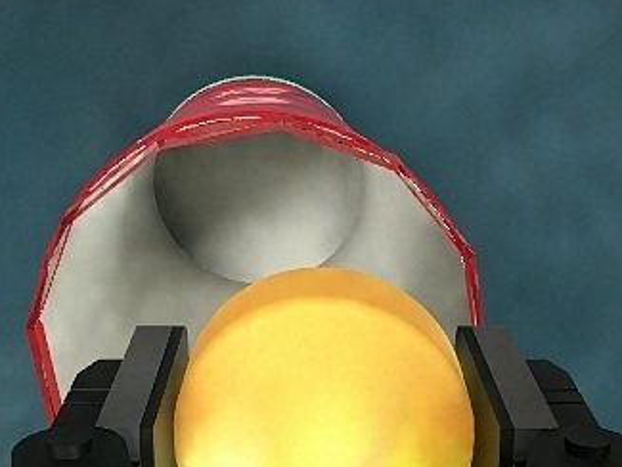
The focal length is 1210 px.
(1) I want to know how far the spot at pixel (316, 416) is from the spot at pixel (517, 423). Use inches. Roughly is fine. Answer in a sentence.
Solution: The spot at pixel (316, 416) and the spot at pixel (517, 423) sit about 1 in from each other.
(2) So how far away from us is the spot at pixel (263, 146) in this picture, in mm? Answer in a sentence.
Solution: The camera sees the spot at pixel (263, 146) at a depth of 291 mm.
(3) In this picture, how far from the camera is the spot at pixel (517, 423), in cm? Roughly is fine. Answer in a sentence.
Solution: The z-distance from the camera to the spot at pixel (517, 423) is 14 cm.
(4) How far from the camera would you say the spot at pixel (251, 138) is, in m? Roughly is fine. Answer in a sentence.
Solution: From the viewpoint of this photo, the spot at pixel (251, 138) is 0.29 m away.
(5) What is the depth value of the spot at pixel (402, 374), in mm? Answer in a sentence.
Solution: The distance between the lens and the spot at pixel (402, 374) is 151 mm.
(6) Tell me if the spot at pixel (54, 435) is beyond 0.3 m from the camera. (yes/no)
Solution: no
